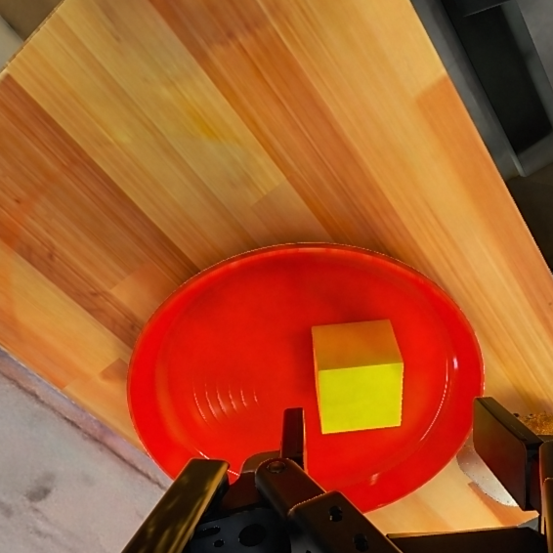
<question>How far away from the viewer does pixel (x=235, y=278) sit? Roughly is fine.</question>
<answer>Around 20 cm</answer>
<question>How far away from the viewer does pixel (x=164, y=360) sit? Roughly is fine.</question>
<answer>Around 22 cm</answer>
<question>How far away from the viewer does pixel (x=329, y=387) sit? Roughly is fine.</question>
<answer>Around 19 cm</answer>
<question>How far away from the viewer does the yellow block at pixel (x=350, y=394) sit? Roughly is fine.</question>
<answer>Around 19 cm</answer>
